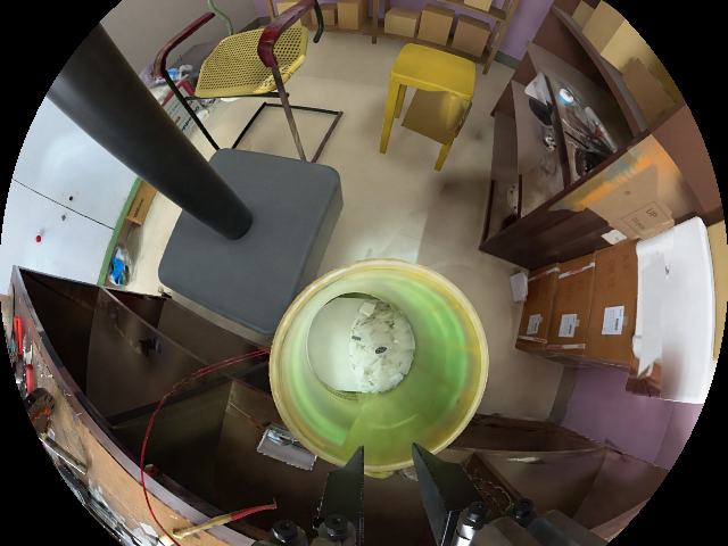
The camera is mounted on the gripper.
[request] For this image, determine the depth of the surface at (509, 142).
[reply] around 106.4 cm
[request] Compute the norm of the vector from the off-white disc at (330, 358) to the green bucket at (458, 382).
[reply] around 29.8 cm
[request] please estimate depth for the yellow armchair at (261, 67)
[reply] around 58.7 cm
